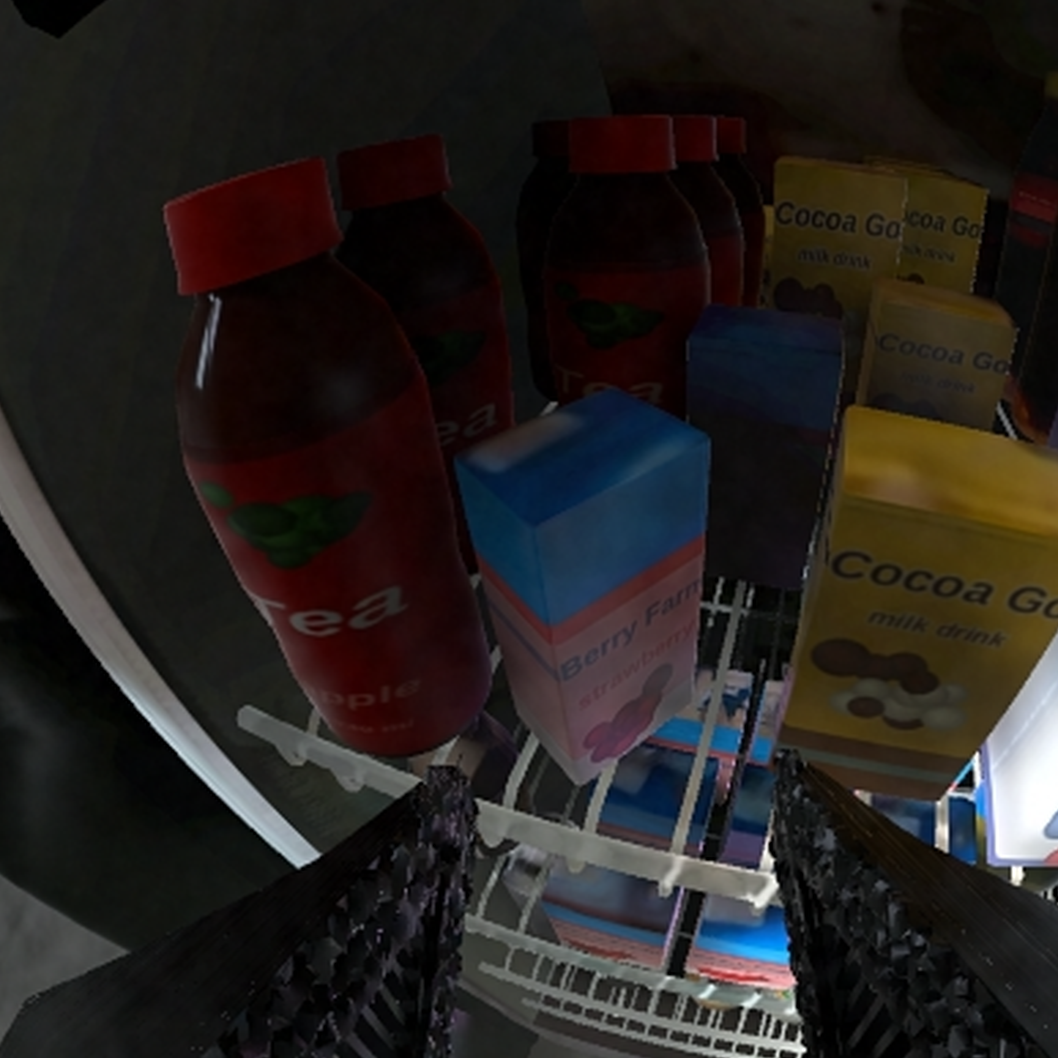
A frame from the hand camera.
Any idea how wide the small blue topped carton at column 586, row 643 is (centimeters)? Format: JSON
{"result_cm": 4.5}
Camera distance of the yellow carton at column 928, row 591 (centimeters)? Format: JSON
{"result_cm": 9.1}
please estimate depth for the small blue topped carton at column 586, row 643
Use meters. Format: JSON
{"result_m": 0.111}
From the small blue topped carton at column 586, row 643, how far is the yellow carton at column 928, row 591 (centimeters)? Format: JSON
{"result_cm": 6.1}
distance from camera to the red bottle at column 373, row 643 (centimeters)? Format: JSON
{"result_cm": 11.6}
